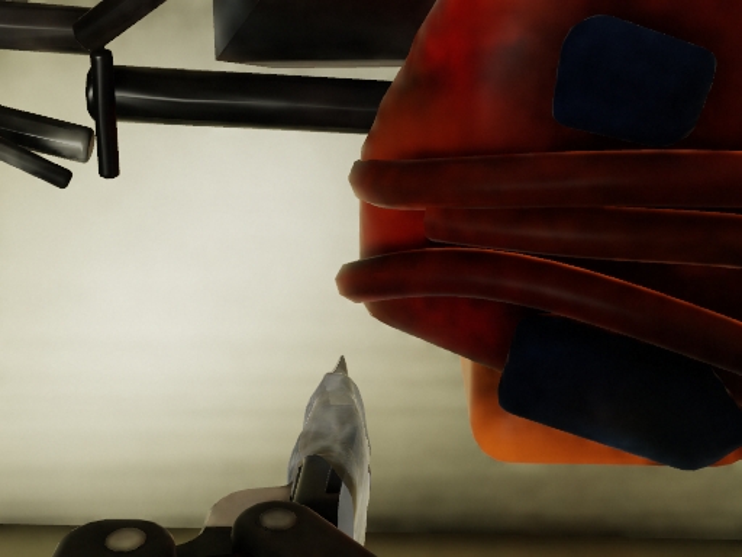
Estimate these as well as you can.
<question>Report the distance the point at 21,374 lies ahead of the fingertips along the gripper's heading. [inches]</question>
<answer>~2.7 inches</answer>
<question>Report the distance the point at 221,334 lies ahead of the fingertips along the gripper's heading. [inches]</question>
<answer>~2.7 inches</answer>
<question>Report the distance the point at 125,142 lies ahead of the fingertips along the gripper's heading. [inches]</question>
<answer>~2.8 inches</answer>
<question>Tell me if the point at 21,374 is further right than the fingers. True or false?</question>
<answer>false</answer>
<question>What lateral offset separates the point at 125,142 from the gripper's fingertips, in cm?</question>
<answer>11.6 centimetres left</answer>
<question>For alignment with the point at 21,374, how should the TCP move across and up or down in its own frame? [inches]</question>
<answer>6.0 inches left, 1.2 inches down</answer>
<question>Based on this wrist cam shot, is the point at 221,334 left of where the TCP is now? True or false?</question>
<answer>true</answer>
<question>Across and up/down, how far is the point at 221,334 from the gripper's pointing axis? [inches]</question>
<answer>3.6 inches left, 0.6 inches down</answer>
